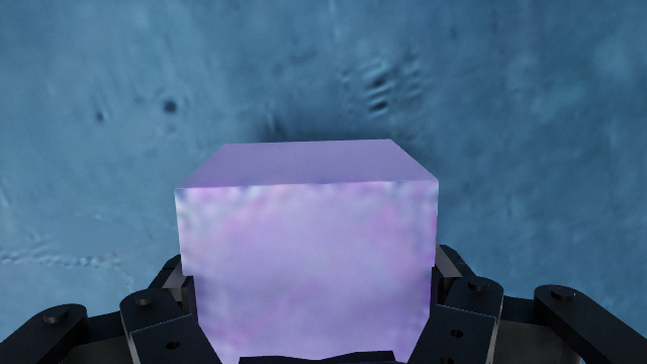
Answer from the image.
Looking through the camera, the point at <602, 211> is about 22 centimeters away.
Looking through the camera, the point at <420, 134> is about 21 centimeters away.
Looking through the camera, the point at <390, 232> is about 12 centimeters away.
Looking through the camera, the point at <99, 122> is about 20 centimeters away.
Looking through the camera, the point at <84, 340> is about 10 centimeters away.
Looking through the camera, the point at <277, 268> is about 12 centimeters away.
